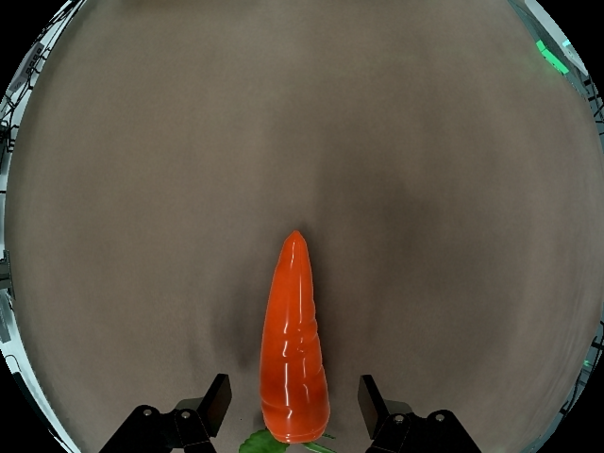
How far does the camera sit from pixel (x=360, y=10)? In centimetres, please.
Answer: 13.2
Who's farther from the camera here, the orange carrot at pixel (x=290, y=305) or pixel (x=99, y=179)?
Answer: pixel (x=99, y=179)
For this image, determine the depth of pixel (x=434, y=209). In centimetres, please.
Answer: 13.2
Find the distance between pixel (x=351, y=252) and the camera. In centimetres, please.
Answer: 13.1
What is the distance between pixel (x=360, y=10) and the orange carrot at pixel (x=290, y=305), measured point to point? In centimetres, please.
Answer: 24.4
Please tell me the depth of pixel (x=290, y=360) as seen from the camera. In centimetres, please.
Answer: 9.7
